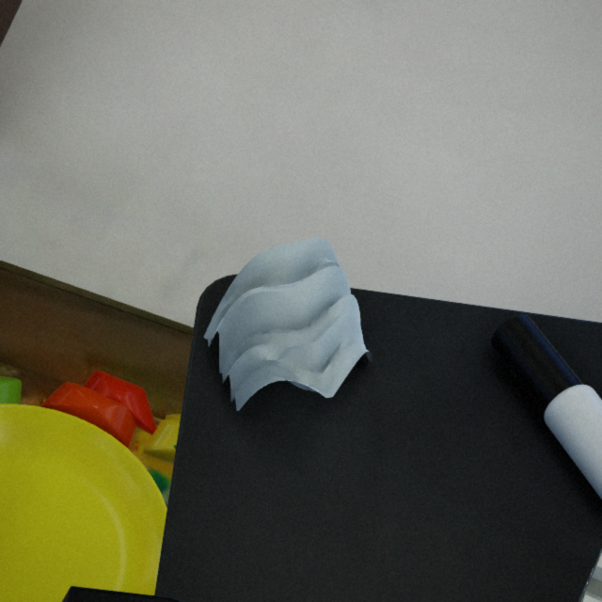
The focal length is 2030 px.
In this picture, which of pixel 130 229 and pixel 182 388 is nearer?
pixel 182 388

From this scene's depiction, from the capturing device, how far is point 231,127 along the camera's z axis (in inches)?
65.17

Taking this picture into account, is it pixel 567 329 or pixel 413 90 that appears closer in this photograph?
pixel 567 329

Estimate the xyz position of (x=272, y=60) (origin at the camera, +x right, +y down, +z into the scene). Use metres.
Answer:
(-0.024, -0.202, 1.708)

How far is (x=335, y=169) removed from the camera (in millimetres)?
1642

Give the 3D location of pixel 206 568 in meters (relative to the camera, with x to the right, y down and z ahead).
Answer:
(-0.027, 0.077, 0.582)

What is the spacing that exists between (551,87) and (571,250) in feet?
0.587

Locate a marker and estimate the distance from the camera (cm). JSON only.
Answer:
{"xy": [521, 339], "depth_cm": 62.7}

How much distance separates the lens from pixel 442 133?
5.521ft

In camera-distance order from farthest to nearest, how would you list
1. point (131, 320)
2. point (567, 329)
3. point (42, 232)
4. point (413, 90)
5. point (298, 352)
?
point (413, 90) > point (42, 232) > point (131, 320) > point (567, 329) > point (298, 352)

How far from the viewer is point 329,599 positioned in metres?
0.580

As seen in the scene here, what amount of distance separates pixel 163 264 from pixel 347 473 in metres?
0.962

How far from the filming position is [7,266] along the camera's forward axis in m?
1.268

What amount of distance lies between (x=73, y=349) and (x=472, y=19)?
61.6 centimetres

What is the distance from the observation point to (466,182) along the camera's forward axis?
1.653m

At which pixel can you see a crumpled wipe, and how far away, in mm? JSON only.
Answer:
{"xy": [299, 302], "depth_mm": 604}

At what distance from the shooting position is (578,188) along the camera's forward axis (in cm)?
166.5

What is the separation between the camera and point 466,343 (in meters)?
0.644

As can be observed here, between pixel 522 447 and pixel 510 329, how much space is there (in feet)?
0.121
